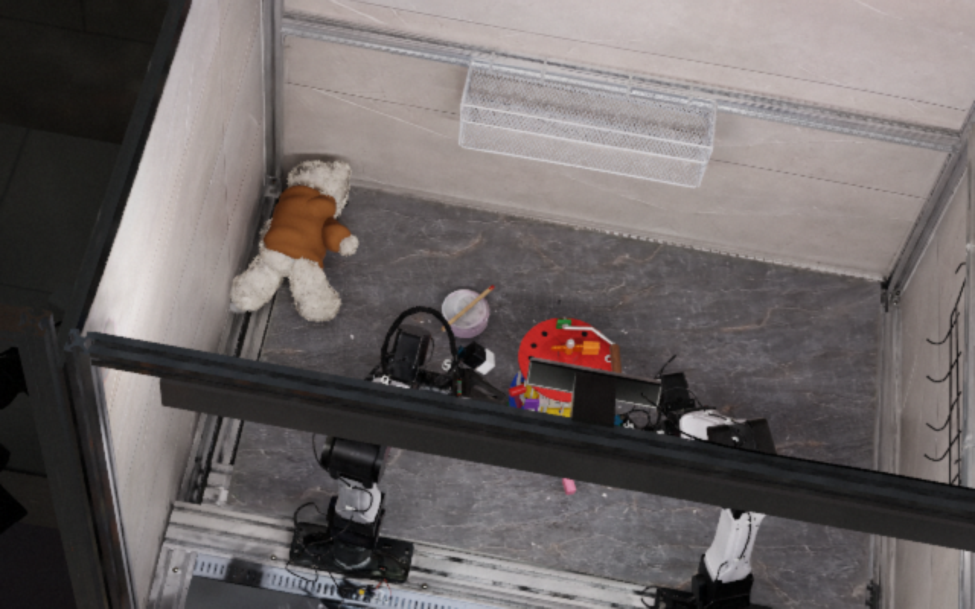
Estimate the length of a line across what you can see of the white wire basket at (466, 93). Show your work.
True size ~ 45.1 cm
Opposite edges: (461, 103), (714, 145)
Size in pixels = sqrt((714 - 461)**2 + (145 - 103)**2) = 256 px
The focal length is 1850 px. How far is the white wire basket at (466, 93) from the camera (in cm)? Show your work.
Depth = focal length * true size / size in pixels = 1850 * 45.1 / 256 = 325.9 cm
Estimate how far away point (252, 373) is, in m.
2.158
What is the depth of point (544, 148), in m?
3.394
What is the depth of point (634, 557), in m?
3.146
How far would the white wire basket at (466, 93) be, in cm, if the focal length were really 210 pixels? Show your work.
Depth = focal length * true size / size in pixels = 210 * 45.1 / 256 = 37.0 cm
